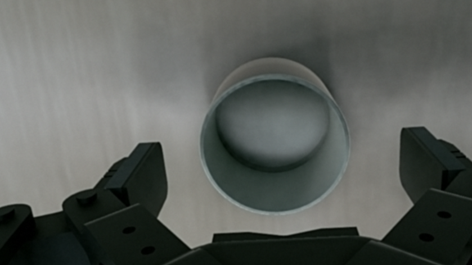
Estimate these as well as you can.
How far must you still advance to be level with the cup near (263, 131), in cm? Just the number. 4.3
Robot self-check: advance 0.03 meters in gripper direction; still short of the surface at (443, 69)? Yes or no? yes
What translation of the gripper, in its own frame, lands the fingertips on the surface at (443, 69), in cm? 7.5 right / 2.2 up / 4.8 forward
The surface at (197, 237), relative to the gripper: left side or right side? left
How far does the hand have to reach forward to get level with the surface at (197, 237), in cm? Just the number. 4.8
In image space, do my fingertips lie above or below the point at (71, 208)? above
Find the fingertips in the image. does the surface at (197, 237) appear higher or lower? lower
